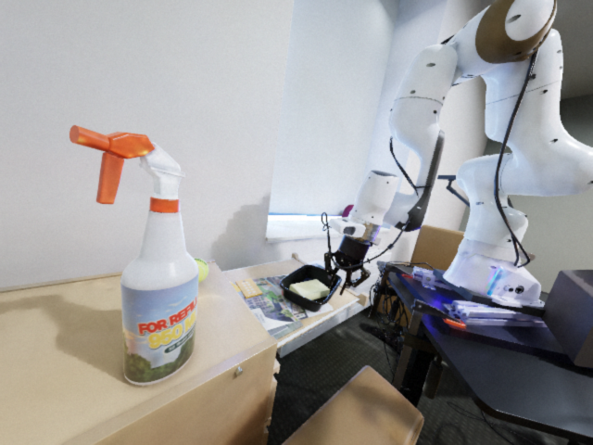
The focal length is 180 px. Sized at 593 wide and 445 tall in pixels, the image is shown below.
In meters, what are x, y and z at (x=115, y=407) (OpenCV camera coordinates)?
(-0.215, 0.219, 0.211)

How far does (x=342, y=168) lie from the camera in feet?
5.245

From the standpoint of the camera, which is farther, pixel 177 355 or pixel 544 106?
pixel 544 106

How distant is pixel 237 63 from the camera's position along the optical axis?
59.7 centimetres

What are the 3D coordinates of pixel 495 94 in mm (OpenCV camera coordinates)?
(464, -300, 415)

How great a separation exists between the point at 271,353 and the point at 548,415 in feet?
1.459

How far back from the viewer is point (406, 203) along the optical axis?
0.466 m

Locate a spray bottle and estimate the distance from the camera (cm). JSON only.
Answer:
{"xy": [158, 285], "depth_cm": 21.2}

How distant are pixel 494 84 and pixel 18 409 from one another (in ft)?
3.122

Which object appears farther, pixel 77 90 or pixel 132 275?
pixel 77 90

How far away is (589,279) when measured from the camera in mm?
394

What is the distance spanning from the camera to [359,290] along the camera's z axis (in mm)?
1276

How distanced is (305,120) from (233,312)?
1269 millimetres

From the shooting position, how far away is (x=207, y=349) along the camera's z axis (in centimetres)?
29.8

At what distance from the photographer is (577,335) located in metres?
0.371

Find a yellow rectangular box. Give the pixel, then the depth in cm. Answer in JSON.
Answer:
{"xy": [249, 286], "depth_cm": 54.2}

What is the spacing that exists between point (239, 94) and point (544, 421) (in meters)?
1.007

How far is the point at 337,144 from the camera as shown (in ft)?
4.896
